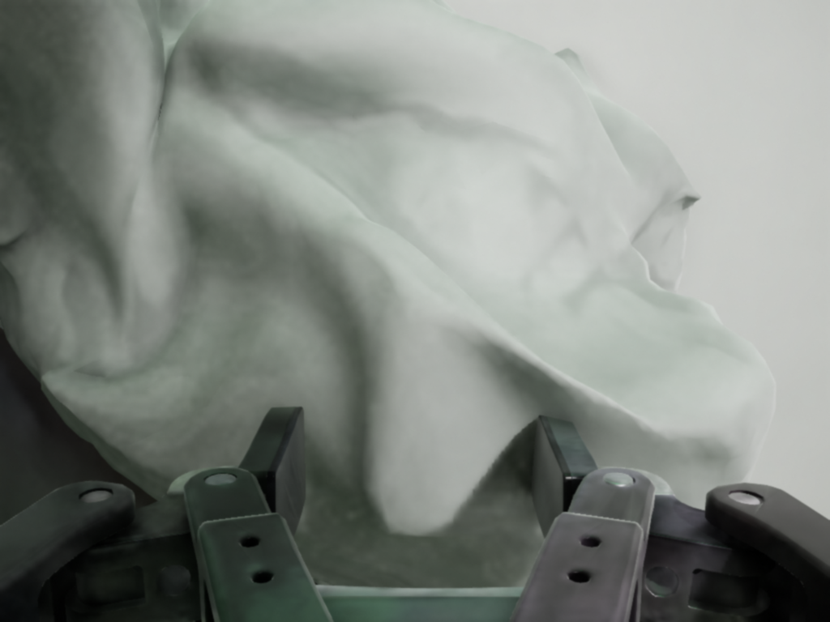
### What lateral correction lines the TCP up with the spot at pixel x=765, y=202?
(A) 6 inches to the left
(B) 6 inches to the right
B

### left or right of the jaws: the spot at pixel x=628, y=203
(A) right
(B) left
A

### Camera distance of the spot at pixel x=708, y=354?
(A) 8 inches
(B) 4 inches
A

